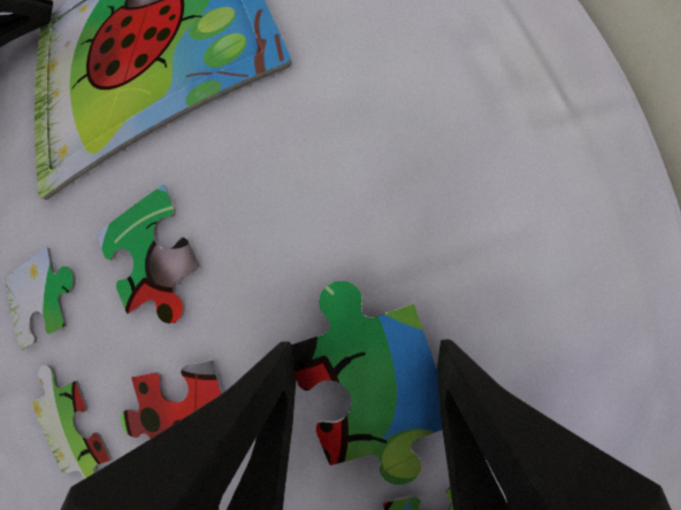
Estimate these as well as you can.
the ladybug puzzle board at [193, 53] left-right offset from the fingertips - left by 3 inches
end effector approach offset of the ladybug puzzle board - 4 inches
wrist frame vert delta from the tool axis to the ladybug puzzle board - up by 4 inches
